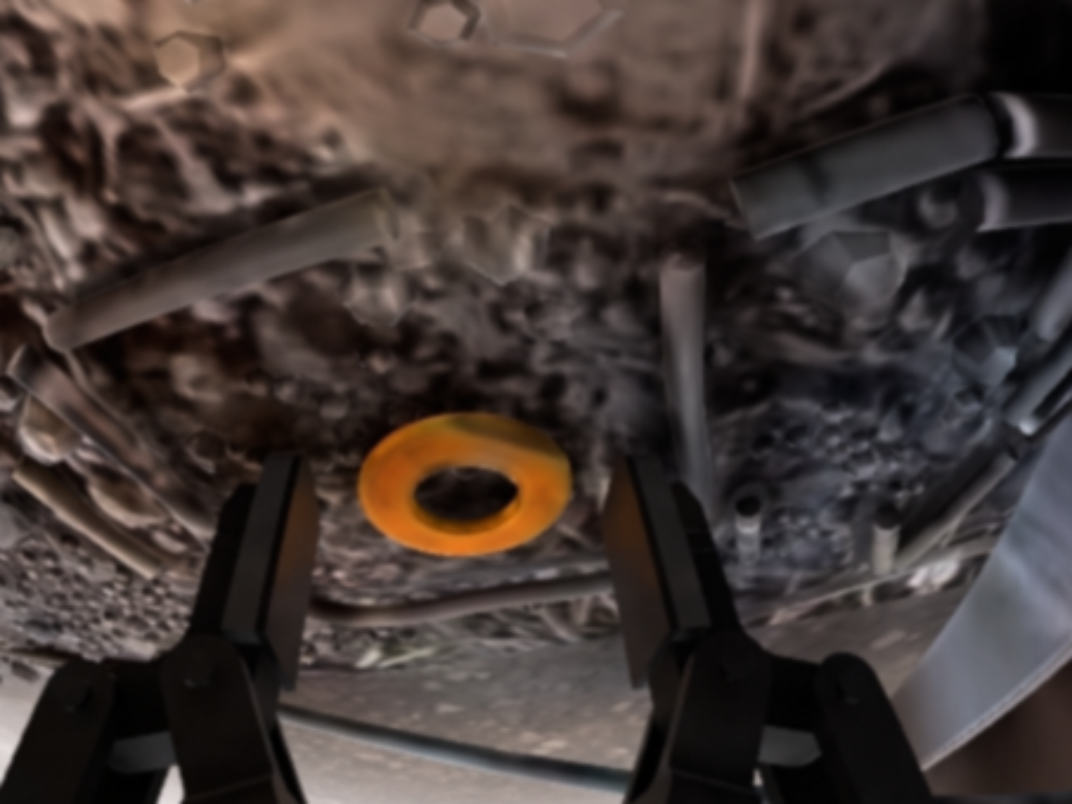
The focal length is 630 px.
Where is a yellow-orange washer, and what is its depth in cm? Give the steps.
Position in the image: (517, 452)
Opposite edges: (357, 484), (572, 484)
Apparent size = 572 − 357 = 215 px
Real size ≈ 4.0 cm
Distance from the camera = focal length × real size / apparent size = 630 × 4.0 / 215 = 11.7 cm
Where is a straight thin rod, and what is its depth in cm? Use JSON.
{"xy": [48, 490], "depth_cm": 12.9}
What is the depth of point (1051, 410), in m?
0.09
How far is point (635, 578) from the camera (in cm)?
9.9
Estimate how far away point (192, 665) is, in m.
0.07
